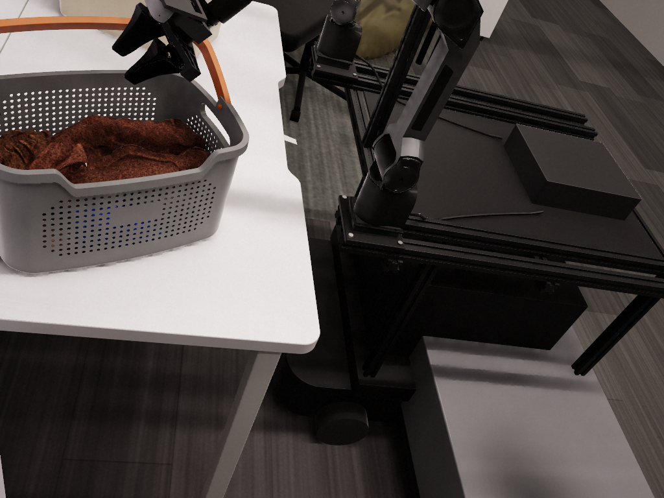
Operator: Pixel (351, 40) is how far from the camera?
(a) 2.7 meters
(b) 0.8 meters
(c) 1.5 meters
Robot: (c)
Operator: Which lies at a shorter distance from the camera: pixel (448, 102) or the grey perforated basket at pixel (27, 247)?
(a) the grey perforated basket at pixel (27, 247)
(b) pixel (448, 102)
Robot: (a)
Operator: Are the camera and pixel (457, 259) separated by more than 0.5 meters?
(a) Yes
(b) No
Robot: (a)
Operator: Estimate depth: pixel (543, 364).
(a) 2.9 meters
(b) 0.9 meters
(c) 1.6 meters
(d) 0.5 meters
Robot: (c)
